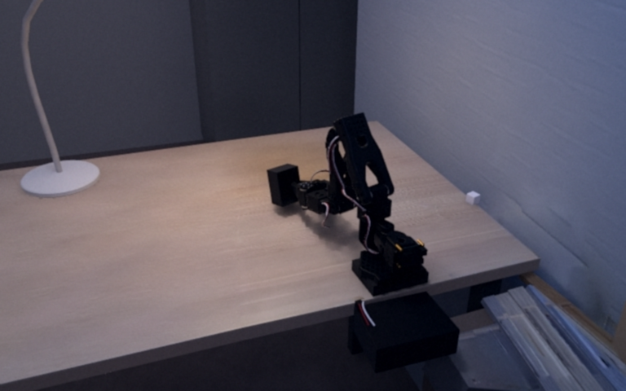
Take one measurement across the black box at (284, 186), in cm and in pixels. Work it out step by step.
True size ≈ 7.8 cm
Opposite edges: (281, 165), (288, 205)
Size in the image = √((288 - 281)² + (205 - 165)²) = 41 px
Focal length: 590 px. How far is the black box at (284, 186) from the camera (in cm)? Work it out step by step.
Depth = focal length · true size / size in the image = 590 · 7.8 / 41 = 112.2 cm
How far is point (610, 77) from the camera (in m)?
0.893
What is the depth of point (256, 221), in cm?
113.0
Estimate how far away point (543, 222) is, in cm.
109.2
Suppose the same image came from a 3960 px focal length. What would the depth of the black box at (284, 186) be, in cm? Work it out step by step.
Depth = focal length · true size / size in the image = 3960 · 7.8 / 41 = 753.4 cm
